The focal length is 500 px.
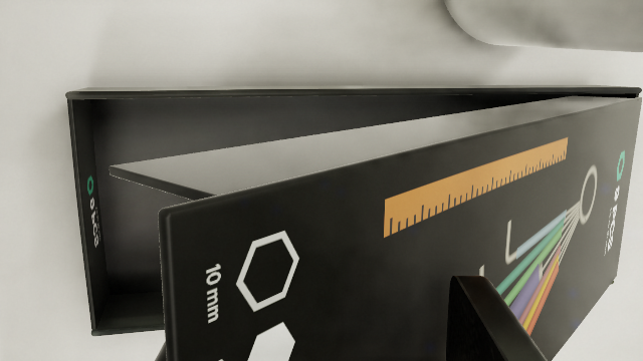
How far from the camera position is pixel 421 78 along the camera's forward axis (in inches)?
9.28

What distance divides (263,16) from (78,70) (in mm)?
80

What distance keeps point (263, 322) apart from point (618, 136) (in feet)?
0.623

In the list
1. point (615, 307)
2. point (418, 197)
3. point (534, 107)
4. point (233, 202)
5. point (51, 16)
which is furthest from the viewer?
point (615, 307)

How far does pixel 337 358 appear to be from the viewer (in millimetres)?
76

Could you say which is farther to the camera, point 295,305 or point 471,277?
point 471,277

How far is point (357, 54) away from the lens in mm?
226

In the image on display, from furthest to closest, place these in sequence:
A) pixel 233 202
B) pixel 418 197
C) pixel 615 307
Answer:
1. pixel 615 307
2. pixel 418 197
3. pixel 233 202

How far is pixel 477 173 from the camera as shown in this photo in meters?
0.104

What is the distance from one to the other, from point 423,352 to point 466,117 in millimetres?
69

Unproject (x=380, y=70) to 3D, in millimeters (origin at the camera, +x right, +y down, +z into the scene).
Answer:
(27, -51, 230)

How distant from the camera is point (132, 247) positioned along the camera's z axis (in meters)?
0.223

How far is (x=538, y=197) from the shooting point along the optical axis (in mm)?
136

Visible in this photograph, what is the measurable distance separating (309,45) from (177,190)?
17.1 cm

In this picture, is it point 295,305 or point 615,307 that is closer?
point 295,305

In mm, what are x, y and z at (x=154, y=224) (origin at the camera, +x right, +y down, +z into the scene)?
(-75, 20, 222)

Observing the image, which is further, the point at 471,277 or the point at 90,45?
the point at 90,45

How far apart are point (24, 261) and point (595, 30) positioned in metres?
0.238

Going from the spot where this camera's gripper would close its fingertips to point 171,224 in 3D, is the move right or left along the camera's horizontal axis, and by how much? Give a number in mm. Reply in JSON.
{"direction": "left", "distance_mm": 20}

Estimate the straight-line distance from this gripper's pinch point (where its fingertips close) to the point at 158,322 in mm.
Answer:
128

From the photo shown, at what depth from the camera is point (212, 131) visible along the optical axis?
8.60 inches

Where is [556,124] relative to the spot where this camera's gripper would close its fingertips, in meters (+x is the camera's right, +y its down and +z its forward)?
(0.061, -0.043, 0.037)

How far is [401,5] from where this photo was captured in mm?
226

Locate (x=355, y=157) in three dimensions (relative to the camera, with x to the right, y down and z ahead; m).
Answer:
(0.005, -0.004, 0.080)

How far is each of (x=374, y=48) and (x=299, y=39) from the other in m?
0.035

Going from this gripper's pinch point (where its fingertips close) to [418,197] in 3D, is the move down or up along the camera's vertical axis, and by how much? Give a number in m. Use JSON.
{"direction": "up", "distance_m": 0.025}

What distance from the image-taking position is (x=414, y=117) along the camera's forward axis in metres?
0.237
